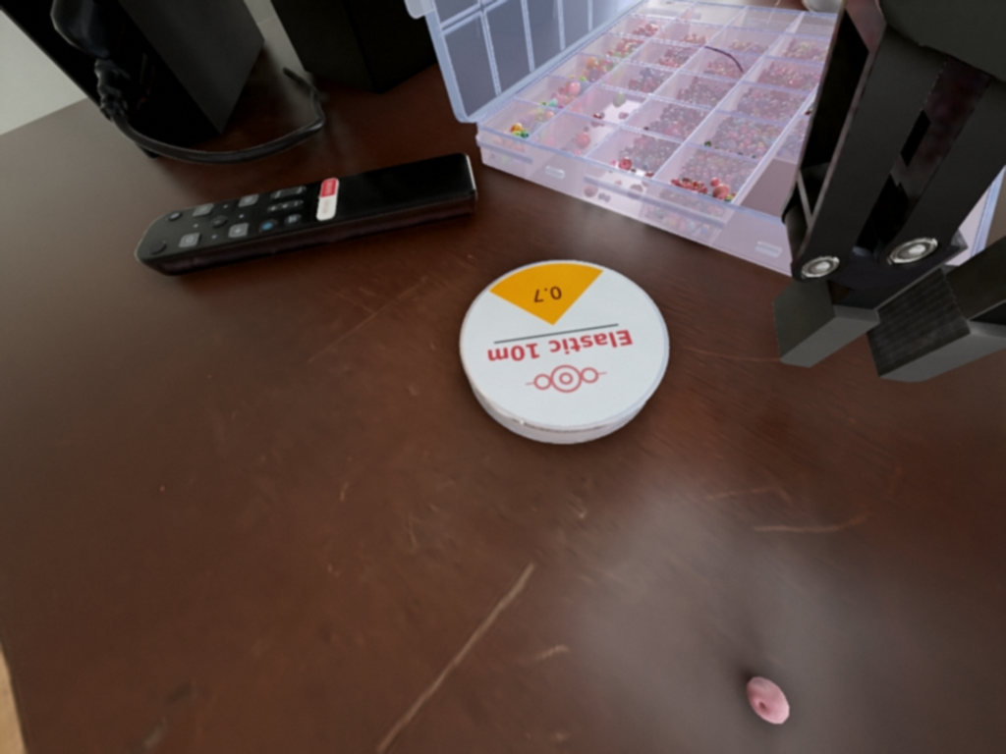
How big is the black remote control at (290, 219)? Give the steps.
True span ≈ 15.9 cm
Edge pixels: (135, 251), (474, 182)
Span in pixels = sqrt((474 - 135)^2 + (251 - 182)^2) = 346 px
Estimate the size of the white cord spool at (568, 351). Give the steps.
True span ≈ 6.5 cm
Edge pixels: (459, 351), (669, 351)
Span in pixels = 669 - 459 = 210 px
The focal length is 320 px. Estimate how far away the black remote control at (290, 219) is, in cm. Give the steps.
Depth = focal length * true span / span in pixels = 320 * 15.9 / 346 = 14.7 cm
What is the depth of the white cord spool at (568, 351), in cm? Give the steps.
Depth = focal length * true span / span in pixels = 320 * 6.5 / 210 = 9.9 cm
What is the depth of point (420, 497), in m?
0.098
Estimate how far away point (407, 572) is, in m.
0.089
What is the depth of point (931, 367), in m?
0.069
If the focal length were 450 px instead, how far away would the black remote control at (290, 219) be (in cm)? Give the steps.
Depth = focal length * true span / span in pixels = 450 * 15.9 / 346 = 20.7 cm
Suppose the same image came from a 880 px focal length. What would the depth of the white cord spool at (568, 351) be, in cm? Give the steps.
Depth = focal length * true span / span in pixels = 880 * 6.5 / 210 = 27.2 cm
